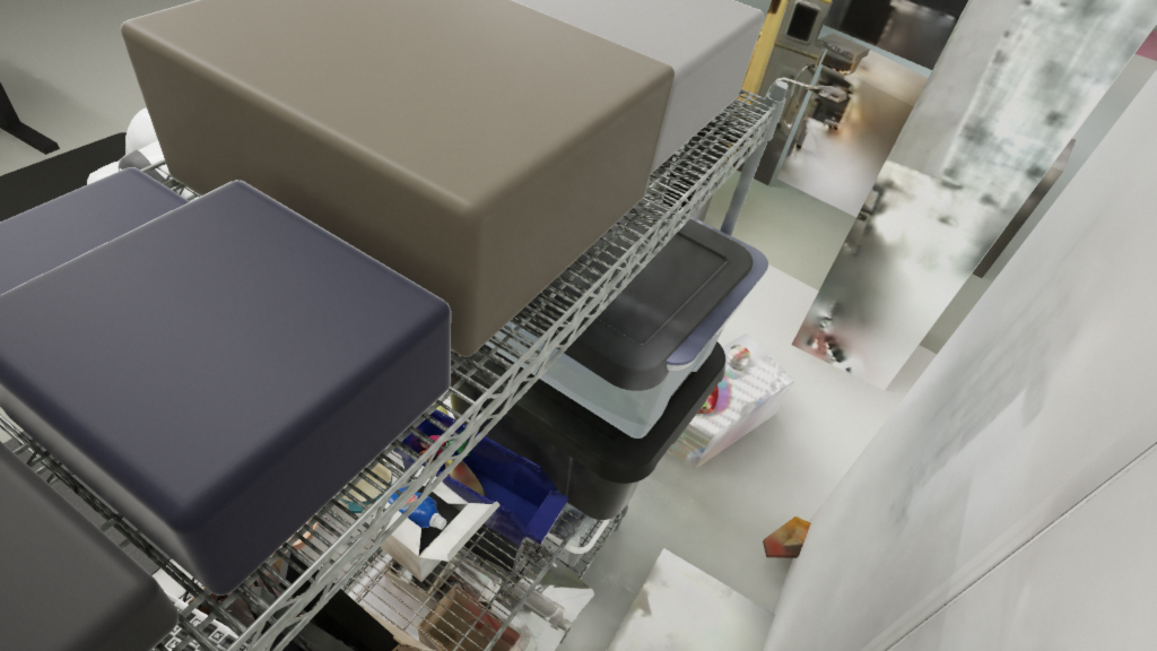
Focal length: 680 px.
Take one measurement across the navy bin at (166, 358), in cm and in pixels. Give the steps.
Real span ≈ 28.4 cm
Opposite edges: (114, 238), (345, 485)
Span in pixels = √((345 - 114)² + (485 - 238)²) = 338 px
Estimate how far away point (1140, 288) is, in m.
0.85
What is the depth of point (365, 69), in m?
0.69
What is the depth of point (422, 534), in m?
1.35
